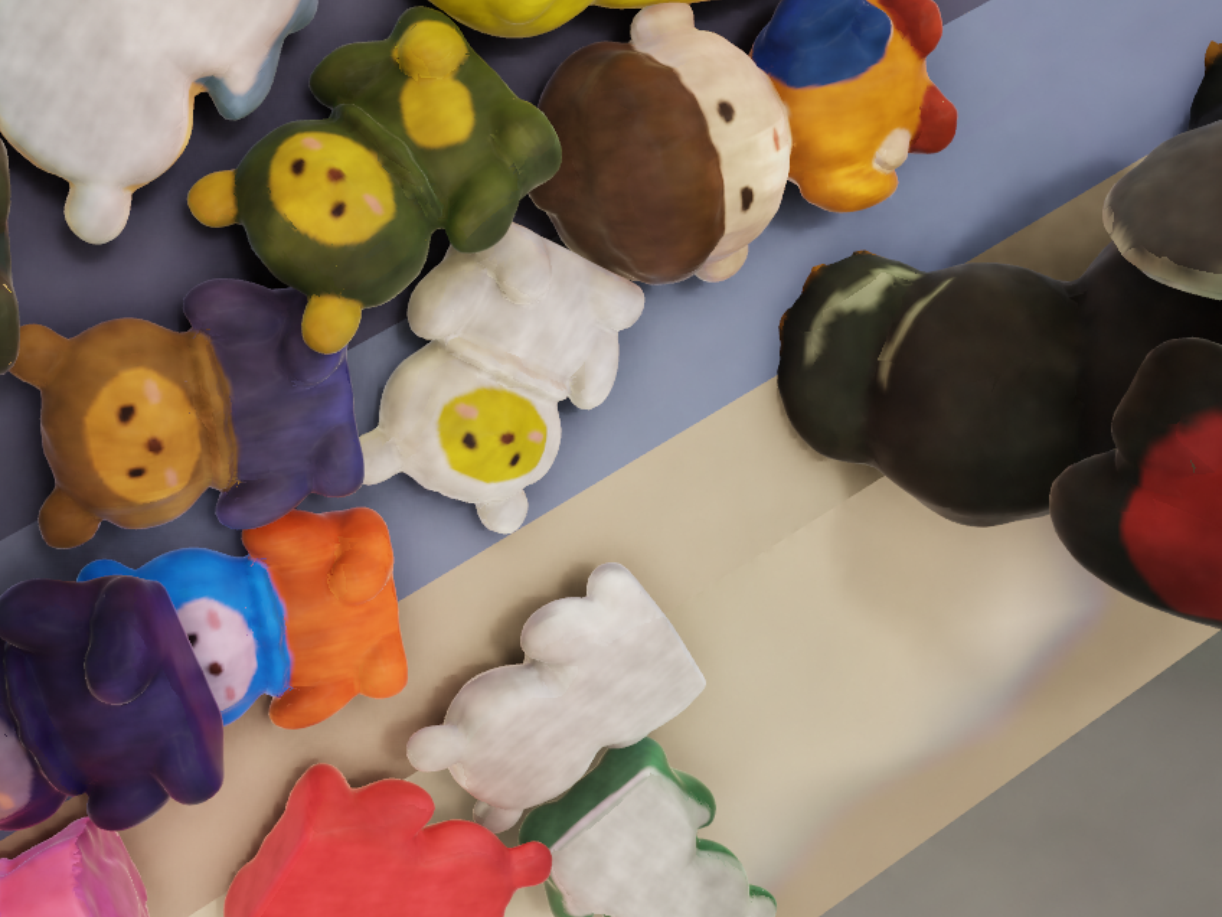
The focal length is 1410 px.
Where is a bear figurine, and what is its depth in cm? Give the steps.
Location: (254, 415)
Edges: (41, 440), (351, 381)
Apparent size = √((351 − 41)² + (440 − 381)²) = 316 px
Real size ≈ 5.1 cm
Depth = focal length × real size / apparent size = 1410 × 5.1 / 316 = 22.8 cm
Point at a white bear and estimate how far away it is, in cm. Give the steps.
Location: (477, 407)
Edges: (449, 497), (551, 240)
Apparent size = √((551 − 449)² + (497 − 240)²) = 277 px
Real size ≈ 4.8 cm
Depth = focal length × real size / apparent size = 1410 × 4.8 / 277 = 24.4 cm
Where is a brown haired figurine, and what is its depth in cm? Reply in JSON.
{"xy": [672, 97], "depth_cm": 23.3}
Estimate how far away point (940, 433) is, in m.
0.263
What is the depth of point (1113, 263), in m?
0.261
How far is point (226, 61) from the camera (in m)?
0.212
